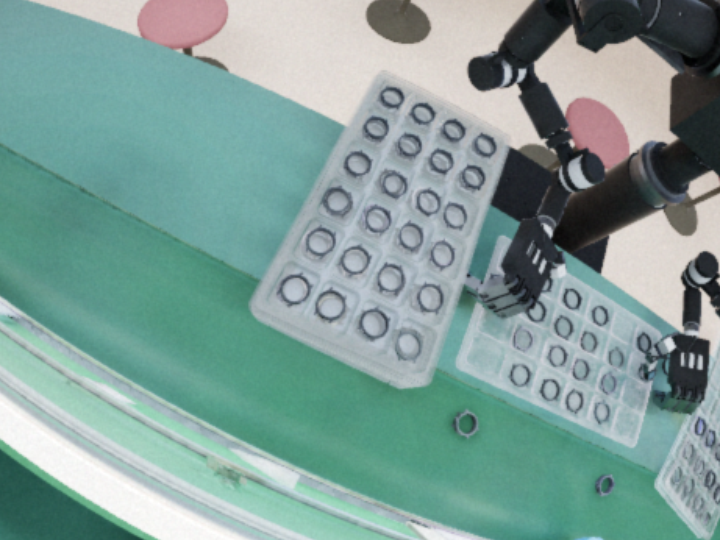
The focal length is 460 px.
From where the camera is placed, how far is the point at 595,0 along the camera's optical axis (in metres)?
0.516

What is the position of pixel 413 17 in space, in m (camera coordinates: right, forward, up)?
(0.264, 2.103, 1.286)

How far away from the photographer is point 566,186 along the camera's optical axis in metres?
0.902

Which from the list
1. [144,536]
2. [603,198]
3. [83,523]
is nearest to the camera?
[144,536]

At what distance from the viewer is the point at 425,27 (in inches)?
83.46

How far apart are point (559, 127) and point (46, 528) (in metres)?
1.326

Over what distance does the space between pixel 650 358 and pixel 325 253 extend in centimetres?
81.8

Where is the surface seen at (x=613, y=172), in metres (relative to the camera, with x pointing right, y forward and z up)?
(0.630, 1.022, 0.254)

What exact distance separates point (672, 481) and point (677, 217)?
1.820 meters

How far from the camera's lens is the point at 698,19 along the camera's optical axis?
20.53 inches

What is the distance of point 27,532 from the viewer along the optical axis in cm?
65.1

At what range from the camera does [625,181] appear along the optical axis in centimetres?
97.0

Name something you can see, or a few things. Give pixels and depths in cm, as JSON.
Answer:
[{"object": "clear plastic compartment tray", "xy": [484, 355], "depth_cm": 94.6}]

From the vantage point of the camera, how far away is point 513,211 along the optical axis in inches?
58.49

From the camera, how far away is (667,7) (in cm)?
52.0

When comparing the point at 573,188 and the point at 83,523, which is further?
the point at 573,188

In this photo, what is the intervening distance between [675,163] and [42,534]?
154.6 cm

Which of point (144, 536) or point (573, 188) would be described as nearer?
point (144, 536)
